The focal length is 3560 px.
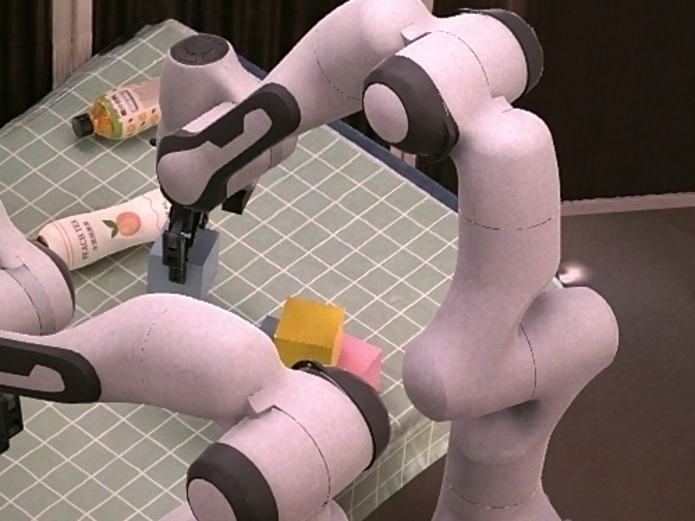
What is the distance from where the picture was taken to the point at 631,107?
17.305 ft

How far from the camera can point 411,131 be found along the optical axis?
147.51 inches

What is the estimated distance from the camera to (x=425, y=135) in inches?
147.59

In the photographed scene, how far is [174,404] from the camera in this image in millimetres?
3405

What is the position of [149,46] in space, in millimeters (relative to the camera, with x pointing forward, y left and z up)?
(4793, 267, 288)

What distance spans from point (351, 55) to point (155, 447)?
0.647 m

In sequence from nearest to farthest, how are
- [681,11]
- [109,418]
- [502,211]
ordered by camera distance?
[502,211] → [109,418] → [681,11]

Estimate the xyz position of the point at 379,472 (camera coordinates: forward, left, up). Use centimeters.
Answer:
(431.6, -3.9, -25.8)

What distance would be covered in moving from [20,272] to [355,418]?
0.422 metres

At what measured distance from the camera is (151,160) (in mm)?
4628

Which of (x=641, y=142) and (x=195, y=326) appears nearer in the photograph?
(x=195, y=326)

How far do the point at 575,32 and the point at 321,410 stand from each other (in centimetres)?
187.2

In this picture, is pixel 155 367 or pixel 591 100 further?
pixel 591 100

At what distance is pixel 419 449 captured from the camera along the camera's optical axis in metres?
4.368

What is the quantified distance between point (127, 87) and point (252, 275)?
33.1cm

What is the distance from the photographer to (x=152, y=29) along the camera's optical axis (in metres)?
4.820

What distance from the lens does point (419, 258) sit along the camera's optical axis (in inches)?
178.48
